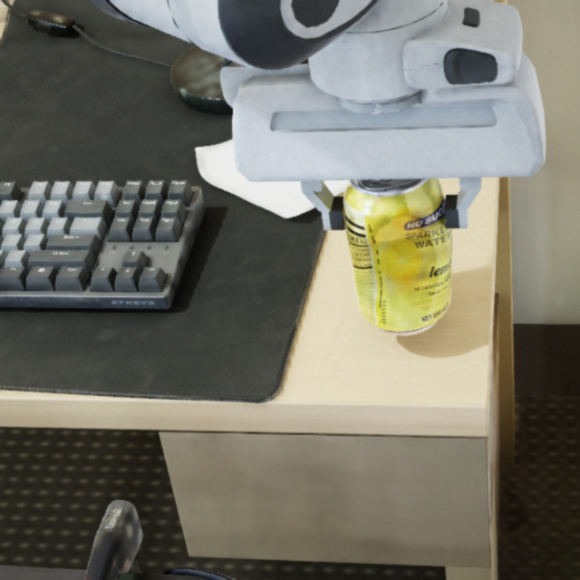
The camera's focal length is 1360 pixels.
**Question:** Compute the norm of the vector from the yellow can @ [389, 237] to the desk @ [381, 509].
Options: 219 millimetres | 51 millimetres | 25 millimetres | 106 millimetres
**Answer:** 219 millimetres

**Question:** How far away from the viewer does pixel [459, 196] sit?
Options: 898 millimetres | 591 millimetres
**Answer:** 898 millimetres

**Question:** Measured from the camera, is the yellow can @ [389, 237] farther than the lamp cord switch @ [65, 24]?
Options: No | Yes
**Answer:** No

